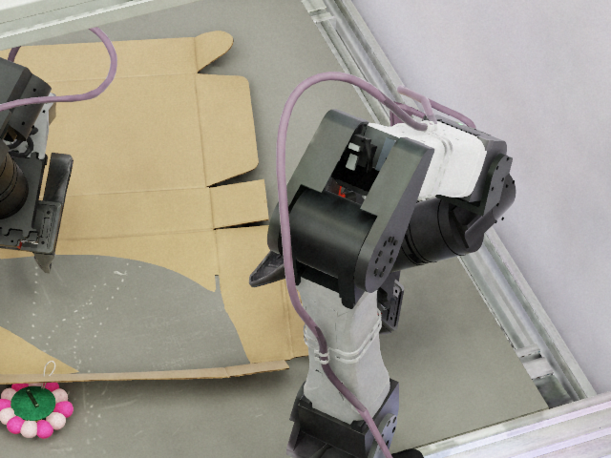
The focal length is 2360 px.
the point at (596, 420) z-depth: 2.3 m
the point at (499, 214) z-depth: 2.2 m
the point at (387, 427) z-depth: 2.1 m
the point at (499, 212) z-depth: 2.2 m
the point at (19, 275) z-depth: 2.4 m
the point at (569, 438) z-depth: 2.2 m
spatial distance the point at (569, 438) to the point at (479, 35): 0.4 m
